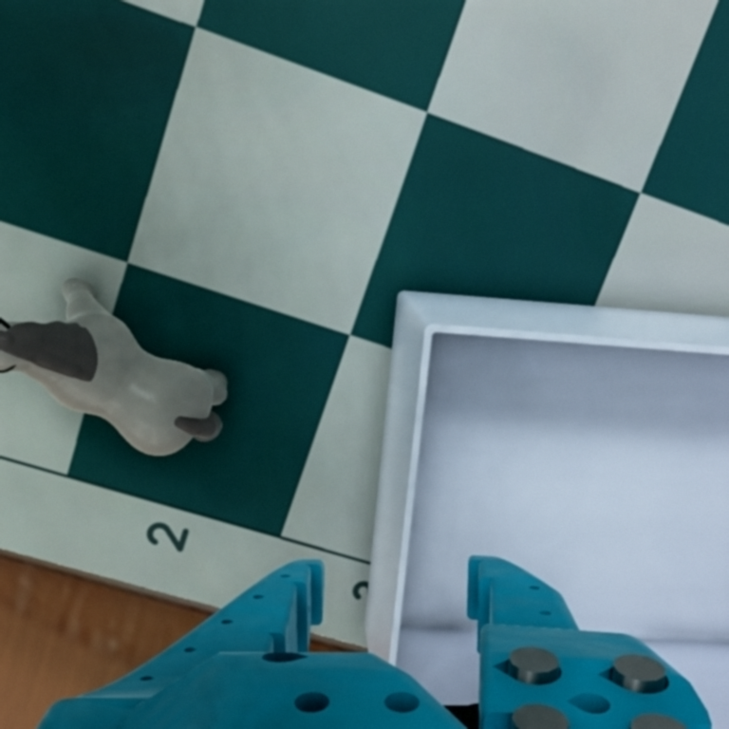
Input: From the camera's point of view, which is nearer: the surface at (659, 529) or the grey toy horse at (171, 410)? Tell me briefly.
Output: The closer one is the grey toy horse at (171, 410).
Input: Is the gap between the camera and the surface at (562, 356) smaller than 40 cm? Write 1 for yes and 0 for no.
Output: 1
Input: How far away from the viewer does the surface at (605, 195) sit, in cm? Tell me briefly.
Output: That's 20.5 cm.
Input: What's the depth to the surface at (715, 136), in cm? Tell me briefly.
Output: 20.4 cm, roughly.
